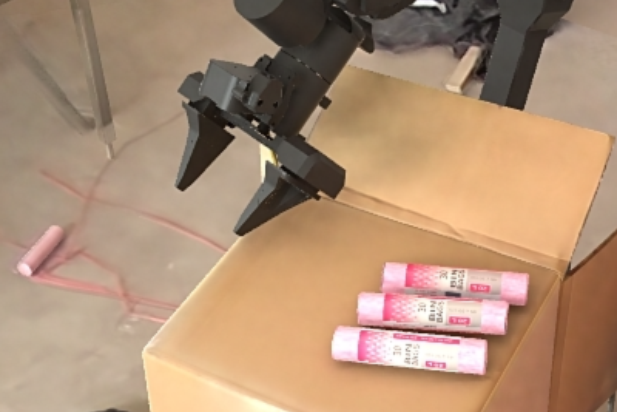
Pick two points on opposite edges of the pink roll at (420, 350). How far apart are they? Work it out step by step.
True size ≈ 12.4 cm
Edges: (331, 342), (487, 357)
Size in pixels = √((487 - 331)² + (357 - 342)²) = 157 px
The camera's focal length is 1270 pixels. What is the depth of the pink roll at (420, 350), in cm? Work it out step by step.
Depth = focal length · true size / size in pixels = 1270 · 12.4 / 157 = 100.3 cm
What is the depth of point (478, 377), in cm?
101.1
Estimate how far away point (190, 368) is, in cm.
103.4
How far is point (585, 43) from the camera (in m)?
2.777
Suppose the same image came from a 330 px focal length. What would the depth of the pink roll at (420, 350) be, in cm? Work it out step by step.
Depth = focal length · true size / size in pixels = 330 · 12.4 / 157 = 26.1 cm
